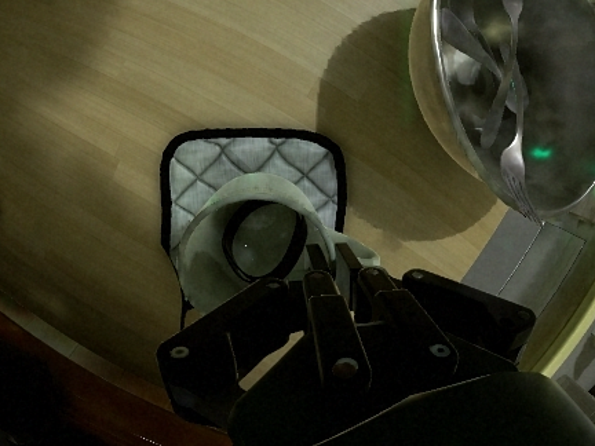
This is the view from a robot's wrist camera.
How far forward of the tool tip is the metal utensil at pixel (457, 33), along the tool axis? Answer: 1.7cm.
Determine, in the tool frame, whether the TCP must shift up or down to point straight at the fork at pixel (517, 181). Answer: Up.
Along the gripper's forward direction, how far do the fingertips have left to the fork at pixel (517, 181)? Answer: 2.1cm.
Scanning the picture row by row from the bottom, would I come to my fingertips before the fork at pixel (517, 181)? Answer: Yes.
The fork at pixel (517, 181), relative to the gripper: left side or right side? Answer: Right.
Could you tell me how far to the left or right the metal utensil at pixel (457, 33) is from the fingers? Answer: Right: 8.6cm.
